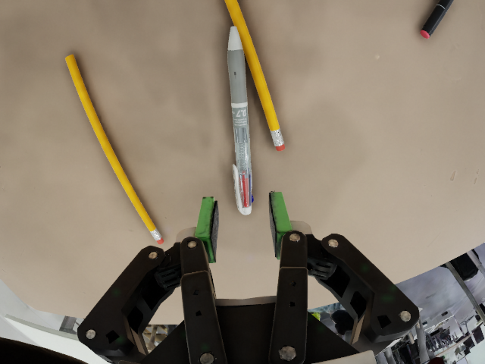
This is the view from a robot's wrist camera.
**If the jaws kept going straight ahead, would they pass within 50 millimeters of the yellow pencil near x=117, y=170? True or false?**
False

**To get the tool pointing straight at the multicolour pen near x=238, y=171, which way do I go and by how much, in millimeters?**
Left by 3 millimeters, up by 10 millimeters

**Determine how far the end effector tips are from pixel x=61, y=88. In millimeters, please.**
172 millimeters

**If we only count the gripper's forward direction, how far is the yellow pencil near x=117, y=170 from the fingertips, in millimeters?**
33 millimeters

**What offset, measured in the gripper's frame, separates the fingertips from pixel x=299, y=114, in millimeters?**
Right by 41 millimeters, up by 51 millimeters, forward by 40 millimeters

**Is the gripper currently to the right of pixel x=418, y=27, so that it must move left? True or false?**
False

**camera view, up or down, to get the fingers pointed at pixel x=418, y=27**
Up

